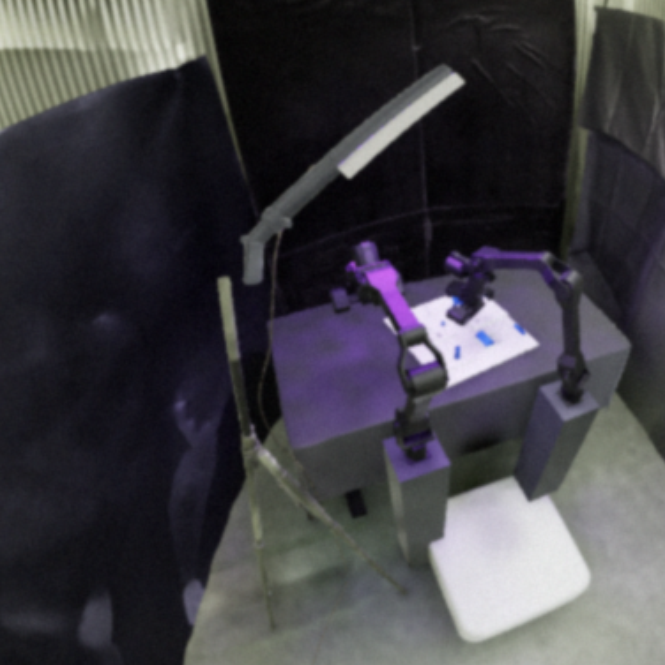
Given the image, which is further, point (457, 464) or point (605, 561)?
point (457, 464)

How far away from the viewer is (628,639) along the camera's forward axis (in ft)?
3.192

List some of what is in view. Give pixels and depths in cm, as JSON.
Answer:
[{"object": "light stand", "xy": [421, 96], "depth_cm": 77.3}]

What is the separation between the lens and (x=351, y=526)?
5.384ft

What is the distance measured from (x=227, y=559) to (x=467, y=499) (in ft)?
3.552

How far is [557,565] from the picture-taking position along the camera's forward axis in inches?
44.33

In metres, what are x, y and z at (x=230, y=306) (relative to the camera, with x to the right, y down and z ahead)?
(-0.188, -0.051, 0.760)

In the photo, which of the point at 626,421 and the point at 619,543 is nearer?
the point at 619,543

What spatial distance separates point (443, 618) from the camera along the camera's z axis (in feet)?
4.127

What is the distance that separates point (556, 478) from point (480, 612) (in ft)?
1.822

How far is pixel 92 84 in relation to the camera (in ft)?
4.340

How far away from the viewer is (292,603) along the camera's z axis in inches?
55.73

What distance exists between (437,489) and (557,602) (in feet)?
2.137

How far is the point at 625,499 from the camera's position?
1.432m

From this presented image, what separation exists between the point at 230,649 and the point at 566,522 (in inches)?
60.25

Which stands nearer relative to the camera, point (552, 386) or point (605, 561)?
point (552, 386)

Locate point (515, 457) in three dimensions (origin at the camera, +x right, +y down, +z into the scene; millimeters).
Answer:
(847, 563, 1735)

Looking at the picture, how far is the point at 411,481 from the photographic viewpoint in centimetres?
98.6
